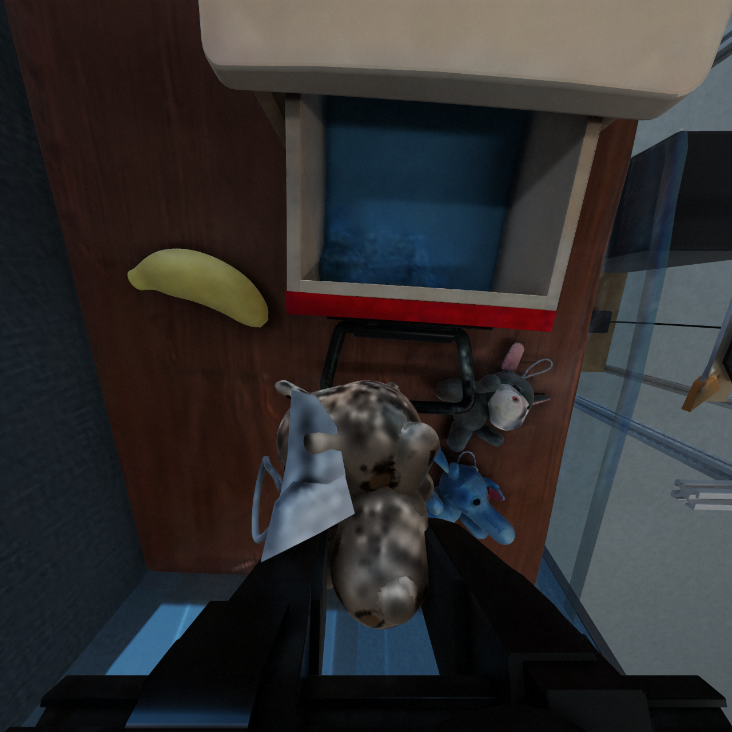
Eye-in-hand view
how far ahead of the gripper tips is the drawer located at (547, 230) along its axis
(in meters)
0.014 metres
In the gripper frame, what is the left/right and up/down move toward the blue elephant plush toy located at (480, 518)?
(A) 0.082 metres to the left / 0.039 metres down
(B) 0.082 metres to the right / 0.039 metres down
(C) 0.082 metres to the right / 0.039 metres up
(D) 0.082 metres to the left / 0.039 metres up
B
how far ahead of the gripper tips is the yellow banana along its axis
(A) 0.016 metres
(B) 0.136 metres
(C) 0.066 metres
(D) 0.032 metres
C
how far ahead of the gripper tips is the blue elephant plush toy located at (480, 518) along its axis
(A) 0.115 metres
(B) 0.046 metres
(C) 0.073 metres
A
